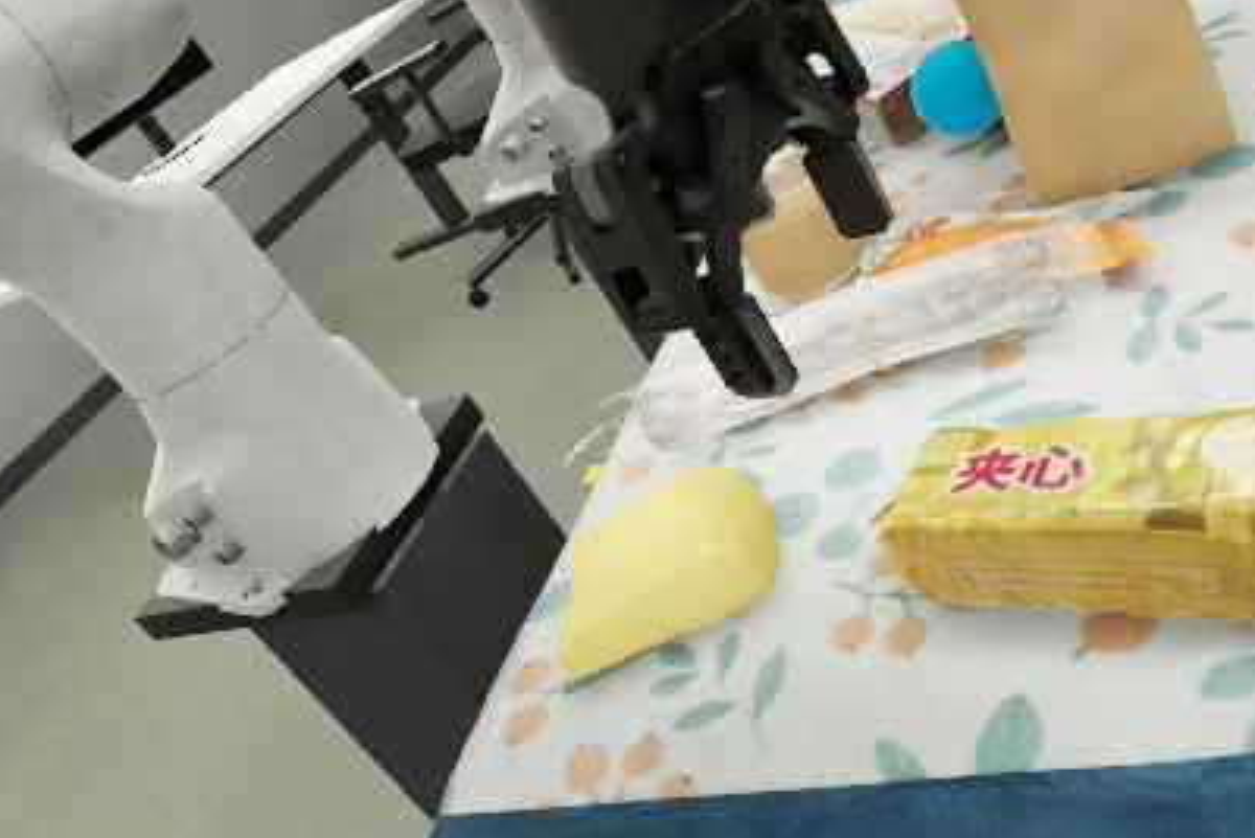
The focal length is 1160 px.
What's the span of the yellow sponge along its longest direction (cm)? A rough figure will do. Tell me briefly. It's about 10 cm long.
What depth does the camera see the gold snack package at (cm)? A rough figure will do. Tell me briefly. Depth: 39 cm.
